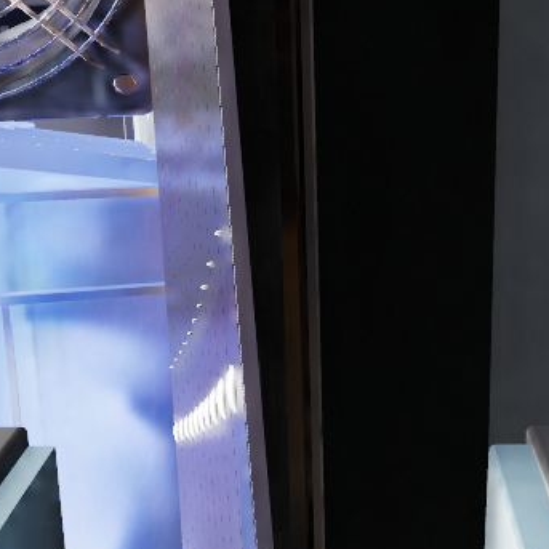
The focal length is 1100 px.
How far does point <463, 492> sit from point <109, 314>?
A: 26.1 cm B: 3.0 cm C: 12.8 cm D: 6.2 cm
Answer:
A
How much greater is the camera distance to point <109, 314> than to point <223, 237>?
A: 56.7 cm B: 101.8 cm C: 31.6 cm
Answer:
C
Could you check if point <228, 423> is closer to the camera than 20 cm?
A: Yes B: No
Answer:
A
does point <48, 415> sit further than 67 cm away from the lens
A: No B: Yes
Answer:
A
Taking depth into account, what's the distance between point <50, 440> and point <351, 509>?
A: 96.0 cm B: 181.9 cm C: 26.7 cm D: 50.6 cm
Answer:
C
